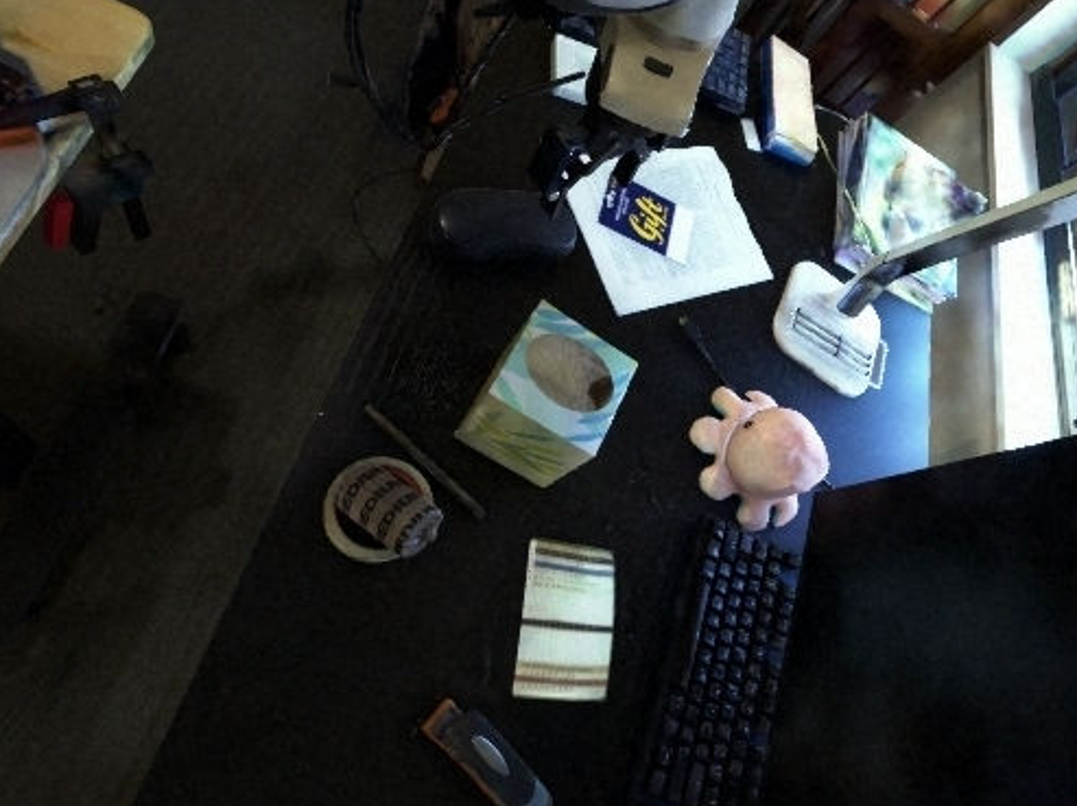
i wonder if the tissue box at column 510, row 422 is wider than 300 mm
No.
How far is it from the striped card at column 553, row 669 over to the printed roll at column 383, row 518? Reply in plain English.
Somewhere around 226 mm.
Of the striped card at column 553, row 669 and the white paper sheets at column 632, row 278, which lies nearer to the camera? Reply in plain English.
The striped card, by the look of it.
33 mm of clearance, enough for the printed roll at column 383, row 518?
No.
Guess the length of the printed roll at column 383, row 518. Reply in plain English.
About 94 mm.
